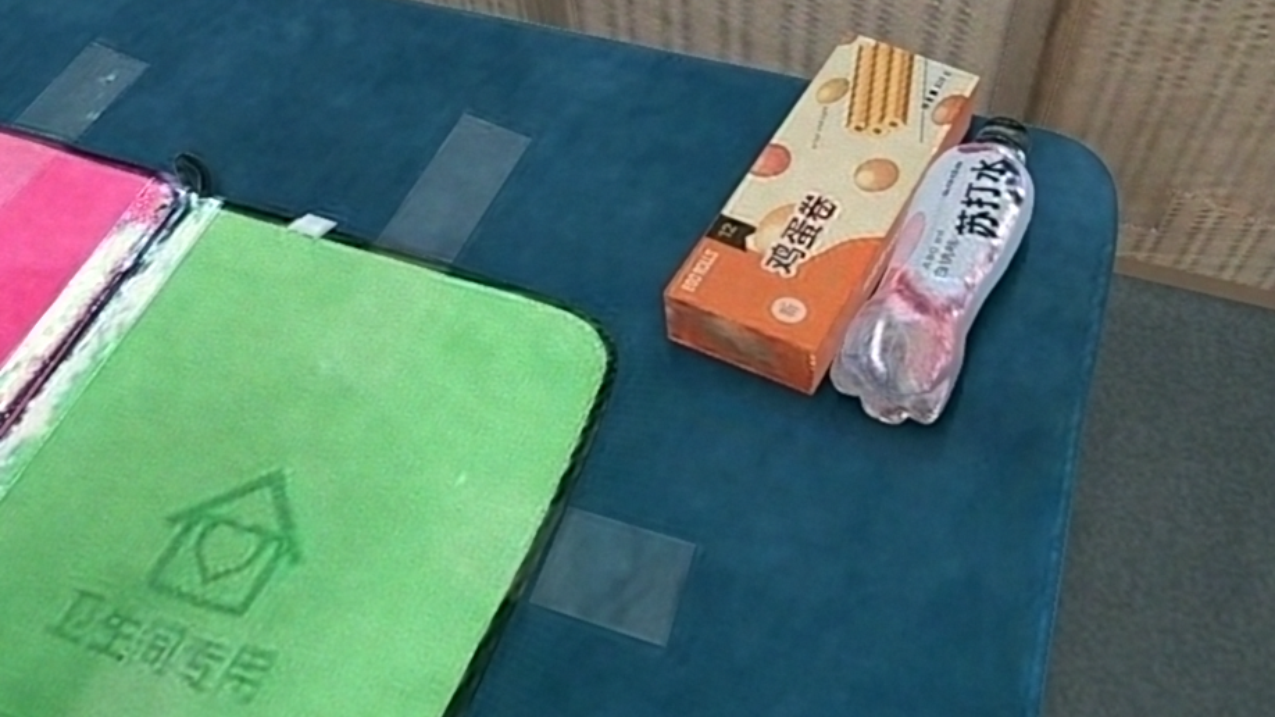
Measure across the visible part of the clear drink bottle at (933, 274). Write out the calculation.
Real size ~ 5.3 cm
Opposite edges: (892, 255), (984, 298)
Size in the image = sqrt((984 - 892)**2 + (298 - 255)**2) = 102 px
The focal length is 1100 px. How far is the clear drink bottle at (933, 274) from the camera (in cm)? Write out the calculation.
Distance from the camera = focal length * real size / size in the image = 1100 * 5.3 / 102 = 57.2 cm
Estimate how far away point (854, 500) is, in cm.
54.8
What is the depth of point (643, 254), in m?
0.643
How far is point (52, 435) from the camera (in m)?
0.579
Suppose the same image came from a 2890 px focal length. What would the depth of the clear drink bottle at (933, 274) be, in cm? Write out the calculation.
Distance from the camera = focal length * real size / size in the image = 2890 * 5.3 / 102 = 150.2 cm
